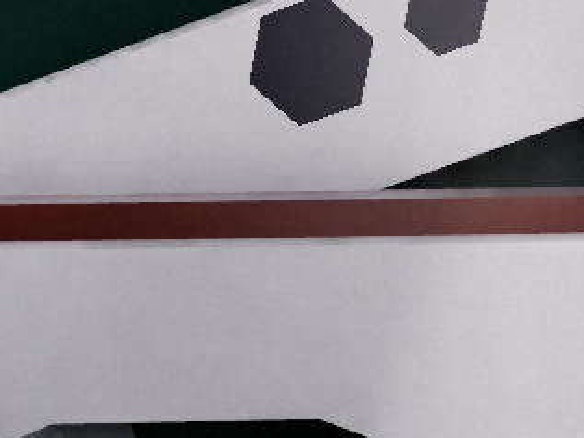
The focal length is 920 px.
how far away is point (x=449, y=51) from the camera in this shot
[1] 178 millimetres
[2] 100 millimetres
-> 2
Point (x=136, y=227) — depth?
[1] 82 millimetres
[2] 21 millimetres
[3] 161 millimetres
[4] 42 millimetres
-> 1
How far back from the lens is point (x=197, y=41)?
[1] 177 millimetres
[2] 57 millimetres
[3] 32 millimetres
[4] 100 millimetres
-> 4
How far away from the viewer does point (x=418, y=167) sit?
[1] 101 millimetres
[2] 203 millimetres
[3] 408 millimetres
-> 1
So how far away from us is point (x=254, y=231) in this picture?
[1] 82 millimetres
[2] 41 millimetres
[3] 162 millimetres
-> 1
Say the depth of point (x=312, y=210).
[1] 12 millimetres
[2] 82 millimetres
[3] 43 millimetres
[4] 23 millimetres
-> 2
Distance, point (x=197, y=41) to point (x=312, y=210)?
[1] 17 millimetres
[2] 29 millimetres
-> 2
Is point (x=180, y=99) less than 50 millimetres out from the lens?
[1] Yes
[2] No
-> 2
